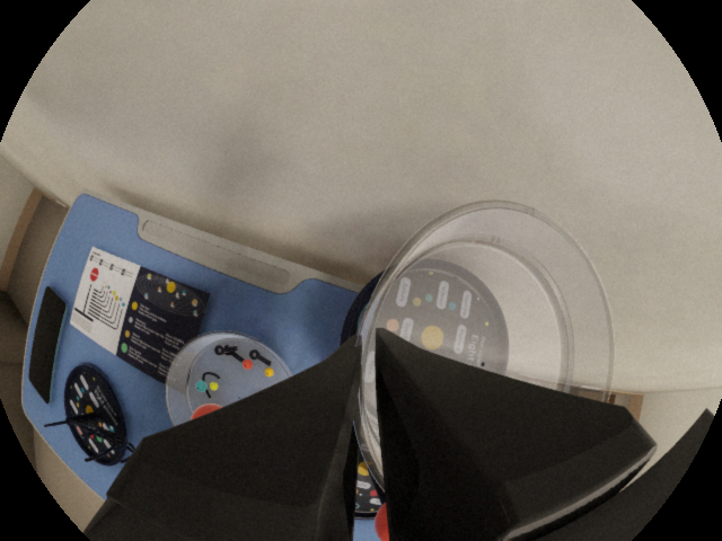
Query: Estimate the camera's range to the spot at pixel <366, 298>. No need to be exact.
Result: 17 cm
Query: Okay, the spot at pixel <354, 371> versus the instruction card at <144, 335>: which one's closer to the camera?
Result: the spot at pixel <354, 371>
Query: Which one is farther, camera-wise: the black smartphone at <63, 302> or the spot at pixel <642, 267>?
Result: the black smartphone at <63, 302>
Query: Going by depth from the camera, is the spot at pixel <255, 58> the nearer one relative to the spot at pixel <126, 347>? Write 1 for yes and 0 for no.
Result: 1
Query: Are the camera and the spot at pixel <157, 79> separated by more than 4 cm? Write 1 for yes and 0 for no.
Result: 1
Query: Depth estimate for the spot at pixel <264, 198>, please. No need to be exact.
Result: 19 cm
